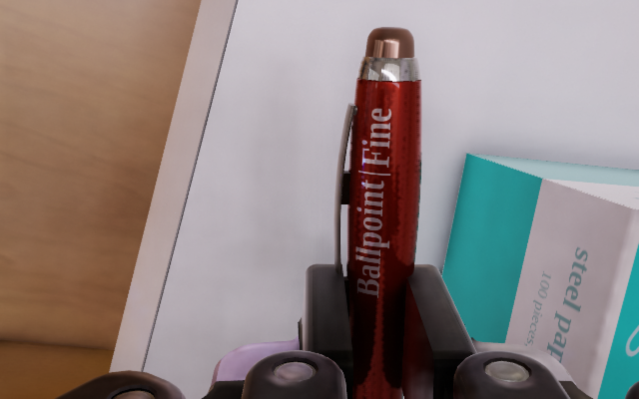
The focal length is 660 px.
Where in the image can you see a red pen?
(390, 155)

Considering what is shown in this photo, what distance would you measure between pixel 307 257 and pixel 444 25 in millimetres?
67

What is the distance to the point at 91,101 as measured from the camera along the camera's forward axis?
0.944 ft

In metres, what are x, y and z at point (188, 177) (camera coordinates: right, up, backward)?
(-0.031, 0.005, -0.154)

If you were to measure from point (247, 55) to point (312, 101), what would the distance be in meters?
0.019

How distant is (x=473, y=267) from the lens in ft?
0.557

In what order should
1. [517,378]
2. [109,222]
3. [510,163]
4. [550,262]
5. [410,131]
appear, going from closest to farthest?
[517,378] → [410,131] → [550,262] → [510,163] → [109,222]

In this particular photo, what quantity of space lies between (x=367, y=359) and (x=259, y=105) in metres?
0.065

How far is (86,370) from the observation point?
0.964ft

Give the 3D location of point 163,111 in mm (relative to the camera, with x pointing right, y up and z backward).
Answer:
(-71, 40, -300)

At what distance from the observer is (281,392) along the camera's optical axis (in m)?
0.074

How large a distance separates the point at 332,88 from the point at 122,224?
0.590 feet

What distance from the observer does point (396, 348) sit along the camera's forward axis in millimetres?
117

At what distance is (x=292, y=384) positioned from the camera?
7.6 centimetres

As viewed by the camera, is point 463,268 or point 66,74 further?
point 66,74

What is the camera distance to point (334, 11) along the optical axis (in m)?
0.153

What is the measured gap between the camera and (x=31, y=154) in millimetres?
284

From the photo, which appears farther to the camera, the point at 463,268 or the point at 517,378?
the point at 463,268
